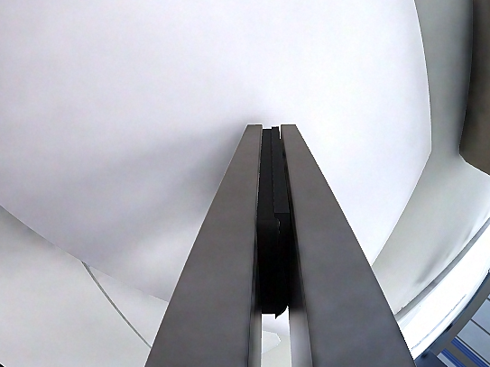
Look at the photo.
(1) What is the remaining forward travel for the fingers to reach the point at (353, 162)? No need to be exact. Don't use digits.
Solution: Four centimetres.
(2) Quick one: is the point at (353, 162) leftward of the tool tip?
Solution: No.
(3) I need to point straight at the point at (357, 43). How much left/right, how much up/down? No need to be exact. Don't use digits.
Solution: Right four centimetres; up four centimetres.
